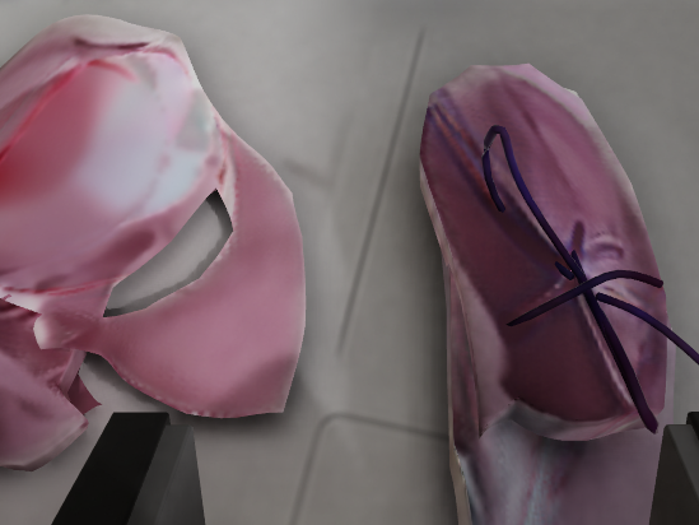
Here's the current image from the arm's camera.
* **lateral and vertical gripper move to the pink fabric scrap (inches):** 2.6 left, then 0.2 up
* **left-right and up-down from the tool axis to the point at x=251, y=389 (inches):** 1.3 left, then 0.9 down
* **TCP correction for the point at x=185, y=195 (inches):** 2.0 left, then 0.1 up
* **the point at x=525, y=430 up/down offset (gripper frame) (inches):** 1.0 down
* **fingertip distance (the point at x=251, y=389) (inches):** 3.0
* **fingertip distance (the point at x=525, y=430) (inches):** 2.4
